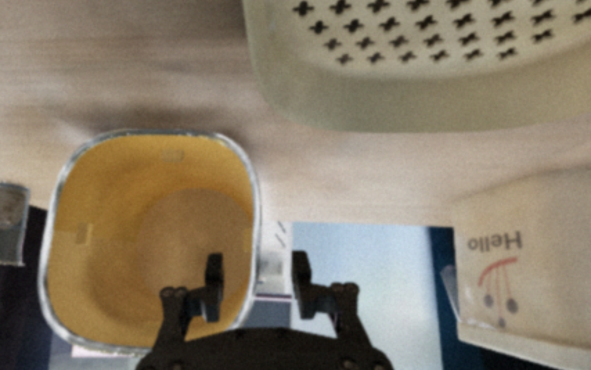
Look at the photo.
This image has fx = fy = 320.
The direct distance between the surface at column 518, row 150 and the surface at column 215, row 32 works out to 23 cm.
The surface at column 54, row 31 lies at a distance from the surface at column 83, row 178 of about 13 cm.
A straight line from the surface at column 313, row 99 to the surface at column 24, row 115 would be 19 cm long.
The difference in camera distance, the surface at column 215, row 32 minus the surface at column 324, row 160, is -14 cm.
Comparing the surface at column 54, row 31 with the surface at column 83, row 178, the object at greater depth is the surface at column 83, row 178.
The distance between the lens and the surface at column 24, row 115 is 18 cm.
